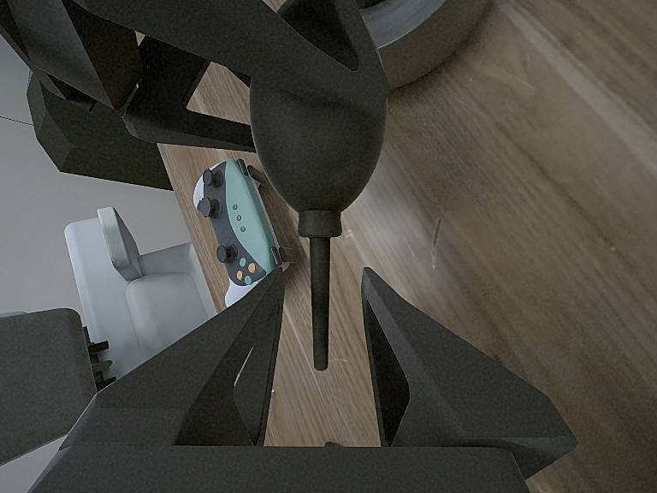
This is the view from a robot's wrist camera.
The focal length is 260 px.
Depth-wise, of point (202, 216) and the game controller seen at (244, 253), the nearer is the game controller seen at (244, 253).
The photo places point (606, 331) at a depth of 15.7cm.
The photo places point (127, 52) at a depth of 7.8cm.
